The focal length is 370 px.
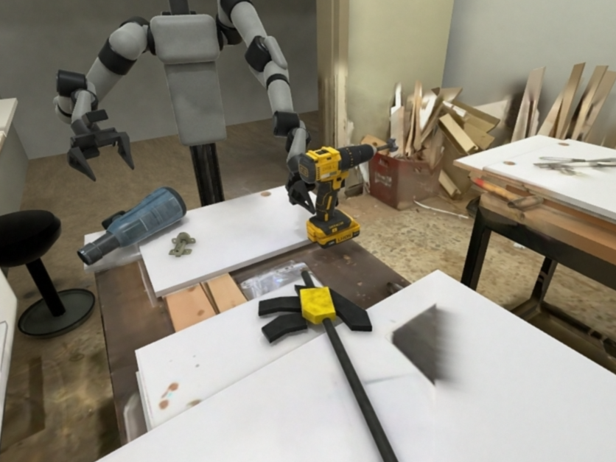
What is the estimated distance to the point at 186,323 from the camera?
2.343 ft

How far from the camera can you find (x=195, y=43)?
116.5 cm

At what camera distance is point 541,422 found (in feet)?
1.501

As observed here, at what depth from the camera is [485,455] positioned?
0.427m

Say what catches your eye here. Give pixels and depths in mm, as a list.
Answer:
- yellow black cordless drill [331,177]: 790 mm
- yellow black bar clamp [327,304]: 621 mm

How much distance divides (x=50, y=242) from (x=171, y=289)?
106.5 centimetres

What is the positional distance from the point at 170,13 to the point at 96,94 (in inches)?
14.50

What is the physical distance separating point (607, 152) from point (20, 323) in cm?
244.9

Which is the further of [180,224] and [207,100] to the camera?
[207,100]

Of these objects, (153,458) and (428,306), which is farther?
(428,306)

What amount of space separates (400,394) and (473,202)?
219.2 centimetres

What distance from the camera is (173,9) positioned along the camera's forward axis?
114.7 cm

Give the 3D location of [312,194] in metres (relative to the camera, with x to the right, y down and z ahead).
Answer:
(0.015, -0.117, 1.195)

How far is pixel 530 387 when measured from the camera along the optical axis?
1.638ft

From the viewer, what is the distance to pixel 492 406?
478 mm

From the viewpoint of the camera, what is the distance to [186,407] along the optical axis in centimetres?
50.8

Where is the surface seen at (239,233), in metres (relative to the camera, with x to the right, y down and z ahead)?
(-0.180, 0.009, 0.969)

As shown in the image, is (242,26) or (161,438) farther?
(242,26)
